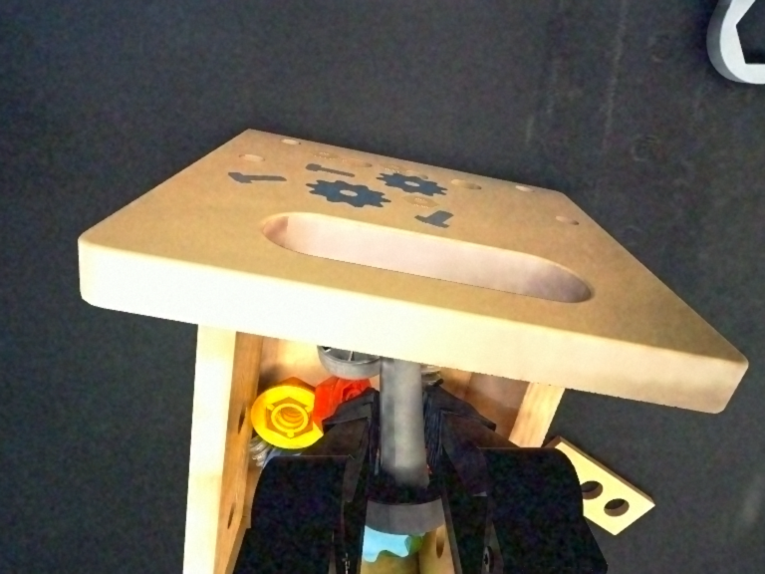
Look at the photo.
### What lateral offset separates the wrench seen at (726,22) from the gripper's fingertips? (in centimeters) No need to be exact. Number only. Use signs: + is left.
-11

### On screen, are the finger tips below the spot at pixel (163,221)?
yes

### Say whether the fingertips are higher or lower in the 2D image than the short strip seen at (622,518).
higher

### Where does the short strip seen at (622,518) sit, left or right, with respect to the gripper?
right

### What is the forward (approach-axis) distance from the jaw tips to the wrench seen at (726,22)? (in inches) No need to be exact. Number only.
1

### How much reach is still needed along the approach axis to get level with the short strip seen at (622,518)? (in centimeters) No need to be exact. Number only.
7

